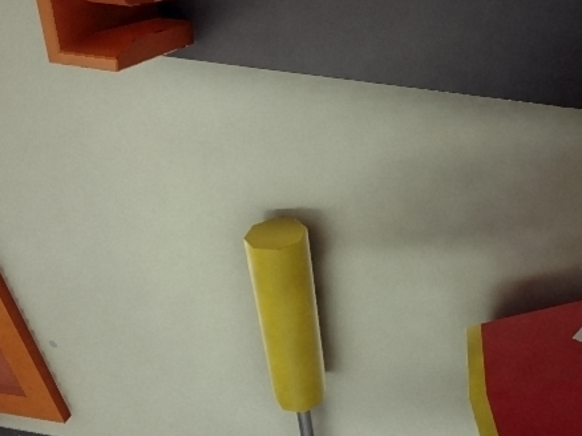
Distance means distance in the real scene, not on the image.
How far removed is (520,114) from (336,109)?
0.147 feet

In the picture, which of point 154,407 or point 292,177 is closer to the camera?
point 292,177

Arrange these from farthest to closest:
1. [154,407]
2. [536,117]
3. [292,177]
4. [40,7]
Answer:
[154,407] → [292,177] → [536,117] → [40,7]

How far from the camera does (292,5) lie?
0.101 m

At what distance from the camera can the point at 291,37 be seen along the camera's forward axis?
0.342ft

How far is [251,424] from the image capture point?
19.9 centimetres

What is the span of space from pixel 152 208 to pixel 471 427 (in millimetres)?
132

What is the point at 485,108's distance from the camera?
109 millimetres

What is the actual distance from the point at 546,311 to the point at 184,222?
0.108 meters

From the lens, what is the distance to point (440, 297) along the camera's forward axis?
5.52 inches

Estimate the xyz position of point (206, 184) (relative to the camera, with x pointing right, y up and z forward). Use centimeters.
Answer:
(-2.6, 1.1, 14.5)

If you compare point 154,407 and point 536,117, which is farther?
point 154,407

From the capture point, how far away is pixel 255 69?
0.399 ft

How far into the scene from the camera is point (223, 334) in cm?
17.6

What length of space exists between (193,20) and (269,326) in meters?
0.087

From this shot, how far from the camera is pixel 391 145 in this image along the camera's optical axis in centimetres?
12.1

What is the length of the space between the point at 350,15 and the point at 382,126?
3.1 centimetres

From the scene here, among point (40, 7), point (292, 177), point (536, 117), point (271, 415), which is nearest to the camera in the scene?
point (40, 7)

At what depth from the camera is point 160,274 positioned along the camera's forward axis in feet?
0.558

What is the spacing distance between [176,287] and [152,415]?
0.259ft

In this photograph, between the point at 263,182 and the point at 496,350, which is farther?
the point at 263,182

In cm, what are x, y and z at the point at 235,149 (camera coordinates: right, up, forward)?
(-1.6, 2.0, 13.5)

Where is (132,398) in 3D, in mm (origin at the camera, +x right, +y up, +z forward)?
(-69, -78, 214)
